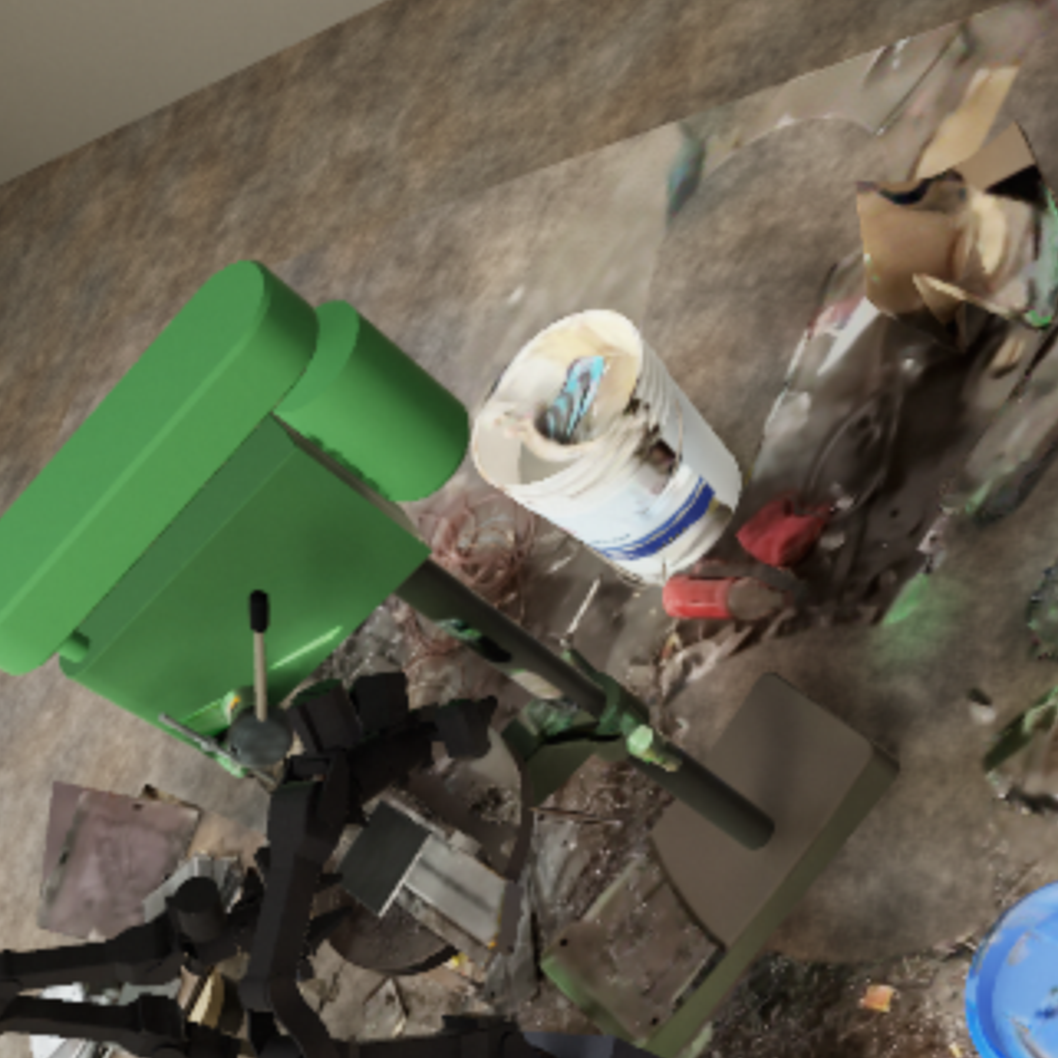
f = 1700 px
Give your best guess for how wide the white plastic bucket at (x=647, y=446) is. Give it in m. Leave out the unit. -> 0.3
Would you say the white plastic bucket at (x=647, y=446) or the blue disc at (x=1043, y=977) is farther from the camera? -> white plastic bucket
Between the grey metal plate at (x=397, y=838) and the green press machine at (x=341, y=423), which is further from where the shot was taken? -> grey metal plate
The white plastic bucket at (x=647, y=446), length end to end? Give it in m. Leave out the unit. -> 0.5
